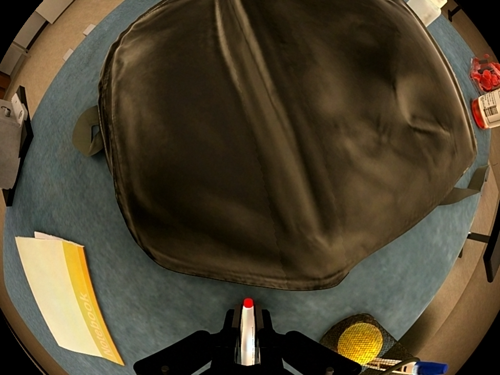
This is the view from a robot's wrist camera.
Query: How distant is the black mesh pen cup near x=331, y=334 from the gripper fingertips? In metres, please.
Result: 0.110
